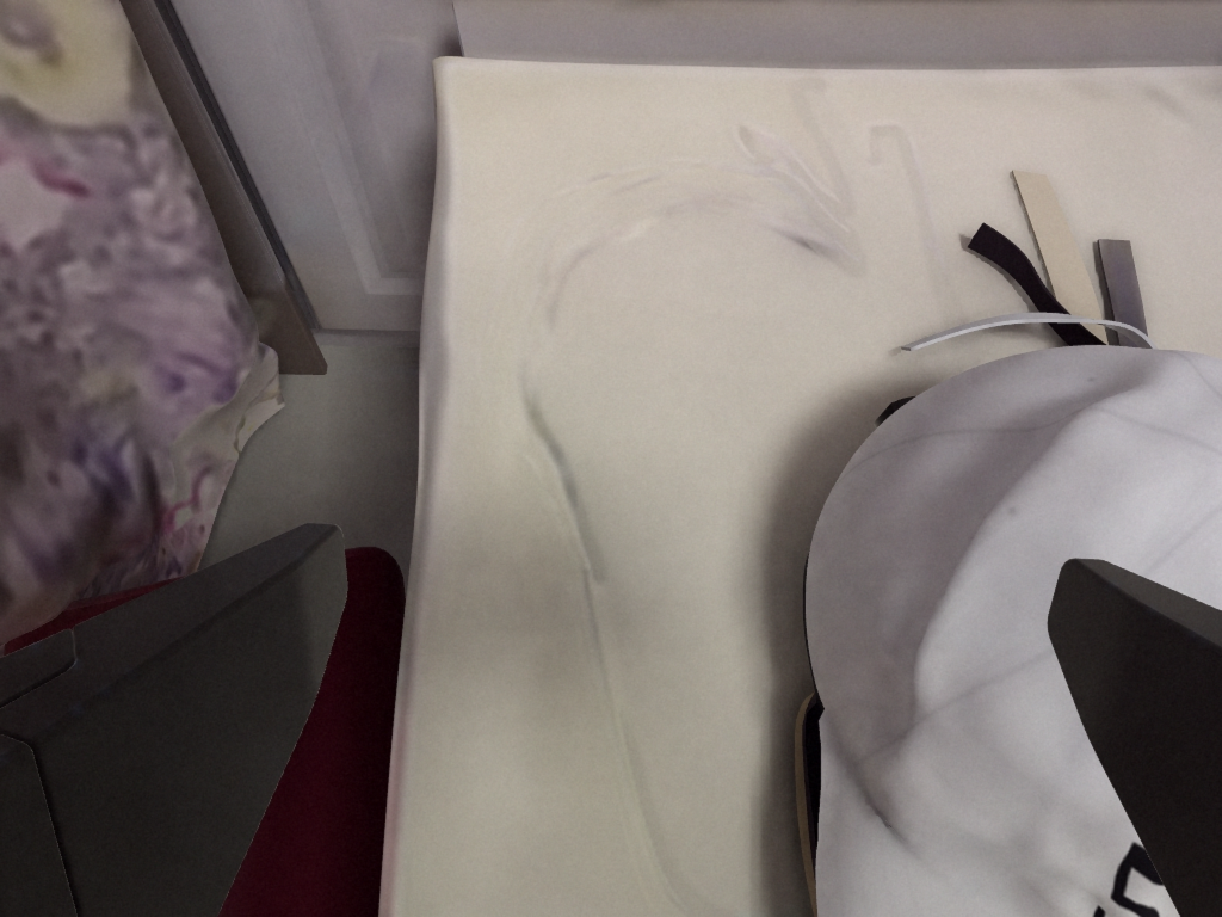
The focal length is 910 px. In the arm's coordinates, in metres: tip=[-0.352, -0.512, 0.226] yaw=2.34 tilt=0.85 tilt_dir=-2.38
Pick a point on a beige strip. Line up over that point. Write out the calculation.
Beige strip: pixel (1065, 266)
Spot straight below the gripper: (624, 790)
Gap right in the image ≈ 0.210 m
Gap up in the image ≈ 0.254 m
Image right, in the arm's axes = (cos(yaw), sin(yaw)) = (cos(2.34), sin(2.34)) = (-0.696, 0.718)
Image up, in the arm's axes = (-sin(yaw), cos(yaw)) = (-0.718, -0.696)
Move = gap right × image right + gap up × image up = 0.210 × (-0.696, 0.718) + 0.254 × (-0.718, -0.696) = (-0.329, -0.026) m
Goal = tip + move = (-0.352, -0.512) + (-0.329, -0.026) = (-0.681, -0.538) m
Distance to move = √((-0.329)² + (-0.026)²) = 0.330 m
Already lined up (within 0.02 m)? 0.330 ≥ 0.02, so no
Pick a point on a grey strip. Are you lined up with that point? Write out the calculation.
Grey strip: pixel (1111, 250)
Spot straight below the gripper: (624, 790)
Gap right in the image ≈ 0.234 m
Gap up in the image ≈ 0.265 m
Image right, in the arm's axes = (cos(yaw), sin(yaw)) = (cos(2.34), sin(2.34)) = (-0.696, 0.718)
Image up, in the arm's axes = (-sin(yaw), cos(yaw)) = (-0.718, -0.696)
Move = gap right × image right + gap up × image up = 0.234 × (-0.696, 0.718) + 0.265 × (-0.718, -0.696) = (-0.353, -0.016) m
Goal = tip + move = (-0.352, -0.512) + (-0.353, -0.016) = (-0.705, -0.528) m
Distance to move = √((-0.353)² + (-0.016)²) = 0.353 m
Lined up (within 0.02 m)? 0.353 ≥ 0.02, so no
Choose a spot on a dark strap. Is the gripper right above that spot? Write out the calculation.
Dark strap: pixel (1022, 274)
Spot straight below the gripper: (624, 790)
Gap right in the image ≈ 0.184 m
Gap up in the image ≈ 0.243 m
Image right, in the arm's axes = (cos(yaw), sin(yaw)) = (cos(2.34), sin(2.34)) = (-0.696, 0.718)
Image up, in the arm's axes = (-sin(yaw), cos(yaw)) = (-0.718, -0.696)
Move = gap right × image right + gap up × image up = 0.184 × (-0.696, 0.718) + 0.243 × (-0.718, -0.696) = (-0.303, -0.037) m
Goal = tip + move = (-0.352, -0.512) + (-0.303, -0.037) = (-0.655, -0.549) m
Distance to move = √((-0.303)² + (-0.037)²) = 0.305 m
Lined up (within 0.02 m)? 0.305 ≥ 0.02, so no
